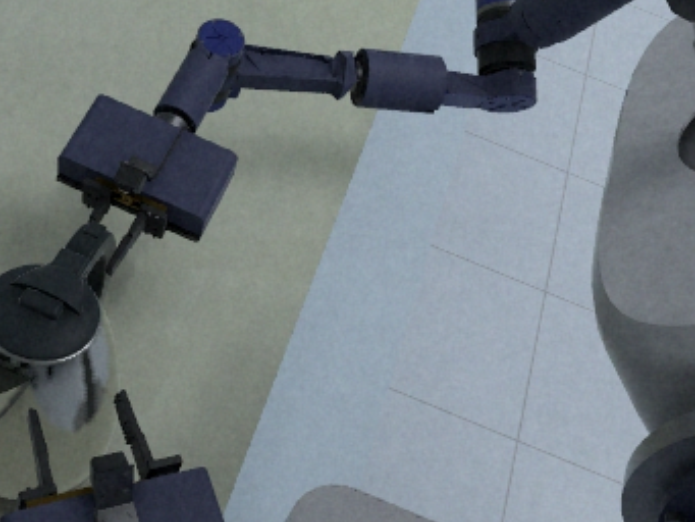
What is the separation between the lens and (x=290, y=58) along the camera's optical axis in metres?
1.151

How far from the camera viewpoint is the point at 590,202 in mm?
2553

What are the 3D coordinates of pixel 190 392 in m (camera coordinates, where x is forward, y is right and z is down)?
(1.056, -0.159, 0.133)

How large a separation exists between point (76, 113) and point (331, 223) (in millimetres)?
333

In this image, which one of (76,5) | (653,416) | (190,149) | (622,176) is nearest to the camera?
(653,416)

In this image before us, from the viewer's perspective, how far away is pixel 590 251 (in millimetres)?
2448

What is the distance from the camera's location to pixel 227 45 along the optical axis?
108.5cm

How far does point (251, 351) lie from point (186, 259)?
134 millimetres

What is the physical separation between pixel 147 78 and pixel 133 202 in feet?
1.283

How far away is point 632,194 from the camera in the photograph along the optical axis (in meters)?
0.614

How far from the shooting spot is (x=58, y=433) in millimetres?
842

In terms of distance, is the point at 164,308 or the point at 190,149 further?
the point at 164,308

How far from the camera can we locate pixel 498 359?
217.3 centimetres

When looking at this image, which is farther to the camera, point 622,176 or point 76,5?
point 76,5

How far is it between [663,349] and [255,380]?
620 mm

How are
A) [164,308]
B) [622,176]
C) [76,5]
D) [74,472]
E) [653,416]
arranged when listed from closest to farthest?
[653,416] → [622,176] → [74,472] → [164,308] → [76,5]

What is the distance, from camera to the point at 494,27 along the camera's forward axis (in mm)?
1214

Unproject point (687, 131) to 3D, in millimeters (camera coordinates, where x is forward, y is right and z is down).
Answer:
(643, 199, -76)

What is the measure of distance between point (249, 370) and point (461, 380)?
3.533ft

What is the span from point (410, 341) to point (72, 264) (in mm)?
1345

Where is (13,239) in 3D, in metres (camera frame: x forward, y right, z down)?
(1.107, -0.359, -0.023)

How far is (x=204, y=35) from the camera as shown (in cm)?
108.2

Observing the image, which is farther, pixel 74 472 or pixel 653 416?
pixel 74 472
